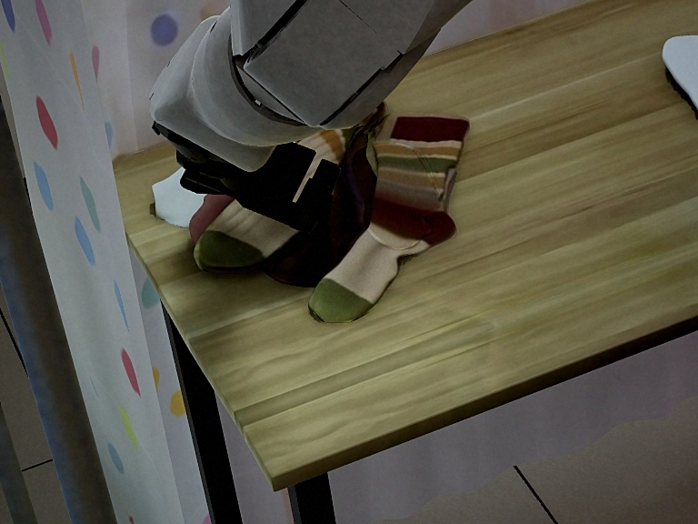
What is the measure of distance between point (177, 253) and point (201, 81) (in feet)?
1.533

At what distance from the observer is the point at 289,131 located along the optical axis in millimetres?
1271

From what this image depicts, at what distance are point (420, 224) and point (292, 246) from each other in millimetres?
119

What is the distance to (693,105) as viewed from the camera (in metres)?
1.854

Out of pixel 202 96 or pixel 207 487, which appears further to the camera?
pixel 207 487

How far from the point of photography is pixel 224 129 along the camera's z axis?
4.396 feet

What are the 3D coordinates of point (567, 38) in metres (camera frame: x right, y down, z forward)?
(0.226, -0.231, 1.972)

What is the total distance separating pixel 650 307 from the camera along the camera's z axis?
5.347 feet

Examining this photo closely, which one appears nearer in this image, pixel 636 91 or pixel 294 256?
pixel 294 256

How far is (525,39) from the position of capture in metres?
1.979

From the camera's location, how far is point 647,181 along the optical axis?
1.768 metres

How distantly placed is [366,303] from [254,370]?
12.0cm

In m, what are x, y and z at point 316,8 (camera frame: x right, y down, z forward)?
(-0.018, -0.144, 1.081)

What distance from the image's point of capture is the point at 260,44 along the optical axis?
1135 millimetres

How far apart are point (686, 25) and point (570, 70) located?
14.0 centimetres

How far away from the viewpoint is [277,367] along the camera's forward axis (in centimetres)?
162.5

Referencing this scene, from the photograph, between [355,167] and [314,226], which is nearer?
[314,226]
